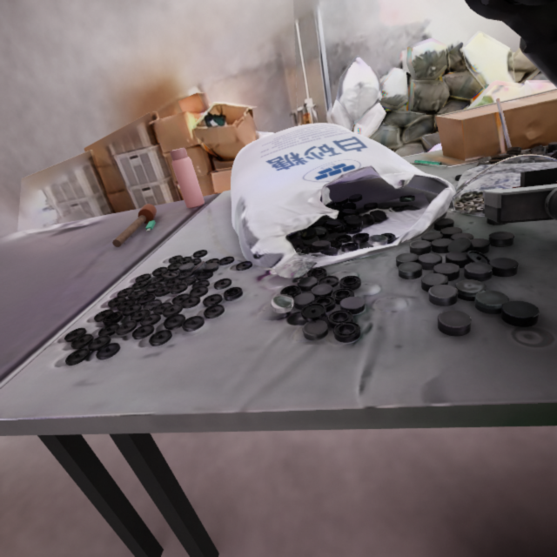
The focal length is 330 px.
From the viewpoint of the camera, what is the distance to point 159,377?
0.432 metres

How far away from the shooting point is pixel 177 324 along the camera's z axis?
0.526 metres

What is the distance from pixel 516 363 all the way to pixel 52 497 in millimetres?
1401

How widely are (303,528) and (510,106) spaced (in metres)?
1.290

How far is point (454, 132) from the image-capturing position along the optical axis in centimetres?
102.4

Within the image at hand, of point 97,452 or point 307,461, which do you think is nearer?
point 307,461

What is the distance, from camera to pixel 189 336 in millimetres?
503

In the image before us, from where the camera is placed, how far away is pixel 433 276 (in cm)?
48.0

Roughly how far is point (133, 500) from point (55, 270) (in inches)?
29.14

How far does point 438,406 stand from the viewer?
31.0cm

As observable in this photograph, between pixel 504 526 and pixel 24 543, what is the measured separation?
130.7 centimetres

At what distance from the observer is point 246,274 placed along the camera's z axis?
65.3 centimetres

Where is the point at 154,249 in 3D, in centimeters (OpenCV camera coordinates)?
(-35.0, -8.2, 94.5)

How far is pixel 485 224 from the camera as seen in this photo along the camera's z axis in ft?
2.046

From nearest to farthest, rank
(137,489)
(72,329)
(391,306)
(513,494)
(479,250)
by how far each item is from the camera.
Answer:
(391,306), (479,250), (72,329), (513,494), (137,489)

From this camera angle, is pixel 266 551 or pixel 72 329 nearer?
pixel 72 329

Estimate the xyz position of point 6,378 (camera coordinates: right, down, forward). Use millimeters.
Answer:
(-420, 154, 517)
